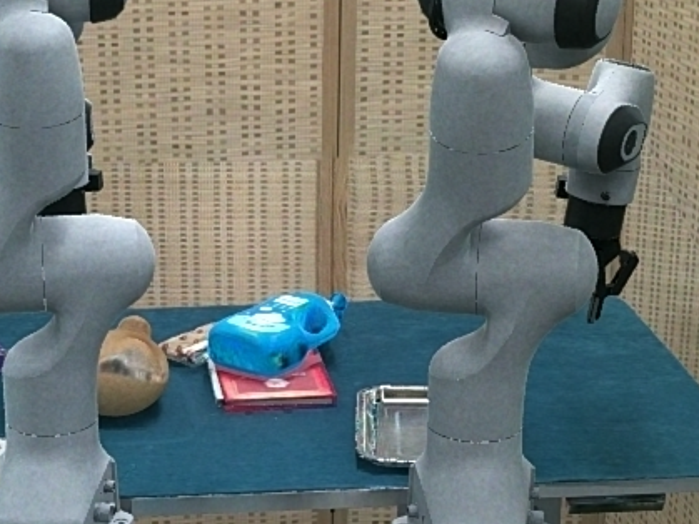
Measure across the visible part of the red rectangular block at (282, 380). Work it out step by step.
Actual span ~ 16.9 cm
Edge pixels: (213, 387), (328, 377)
Span in pixels = sqrt((328 - 213)**2 + (387 - 377)**2) = 115 px
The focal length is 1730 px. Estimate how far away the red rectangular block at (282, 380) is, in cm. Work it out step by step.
Depth = focal length * actual span / span in pixels = 1730 * 16.9 / 115 = 254.2 cm
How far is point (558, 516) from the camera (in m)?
2.61
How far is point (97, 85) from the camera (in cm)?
303.1
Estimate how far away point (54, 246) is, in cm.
194.9
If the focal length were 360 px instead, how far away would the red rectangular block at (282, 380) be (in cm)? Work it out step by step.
Depth = focal length * actual span / span in pixels = 360 * 16.9 / 115 = 52.9 cm
